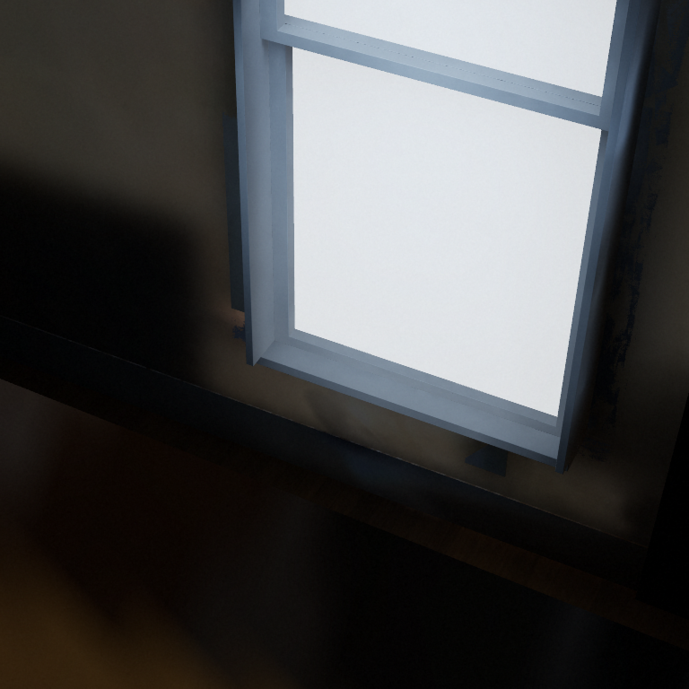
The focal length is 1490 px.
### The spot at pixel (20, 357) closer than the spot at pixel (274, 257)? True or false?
False.

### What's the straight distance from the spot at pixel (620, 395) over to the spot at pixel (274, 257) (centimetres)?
About 89 cm apart.

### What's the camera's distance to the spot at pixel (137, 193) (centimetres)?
Roughly 376 cm.

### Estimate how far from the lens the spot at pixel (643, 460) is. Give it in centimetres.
I'd say 353 cm.

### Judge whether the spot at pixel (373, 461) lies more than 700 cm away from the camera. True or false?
False.

